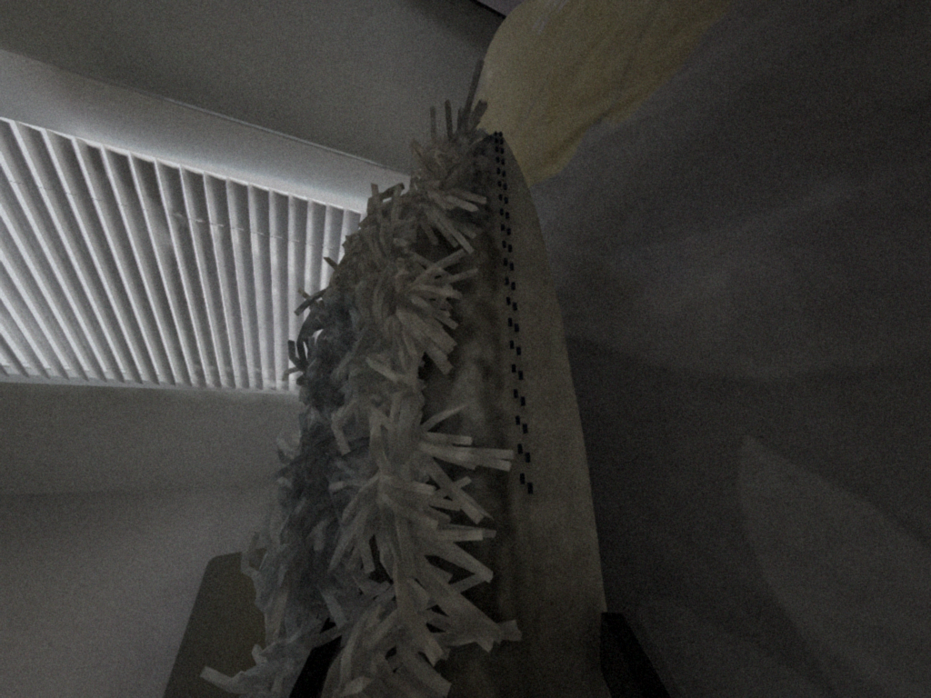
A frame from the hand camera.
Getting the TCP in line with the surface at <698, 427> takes 104 millimeters to the right and 61 millimeters up.
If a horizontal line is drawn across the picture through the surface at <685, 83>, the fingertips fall below it.
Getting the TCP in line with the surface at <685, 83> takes 110 millimeters to the right and 233 millimeters up.
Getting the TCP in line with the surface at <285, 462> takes 82 millimeters to the left and 48 millimeters up.
